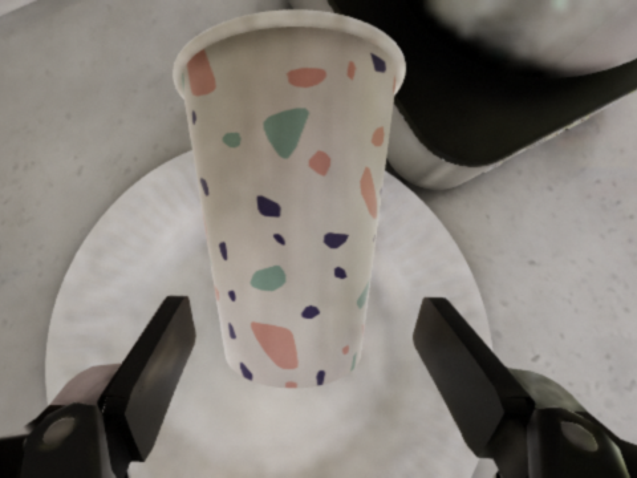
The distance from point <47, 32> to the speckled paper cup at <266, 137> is 229 mm.
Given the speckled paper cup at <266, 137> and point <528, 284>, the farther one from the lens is point <528, 284>.
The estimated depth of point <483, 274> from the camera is 171 mm.
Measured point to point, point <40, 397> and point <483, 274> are 262 mm apart.
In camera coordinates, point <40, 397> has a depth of 124 mm.
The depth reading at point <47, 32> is 159 mm.
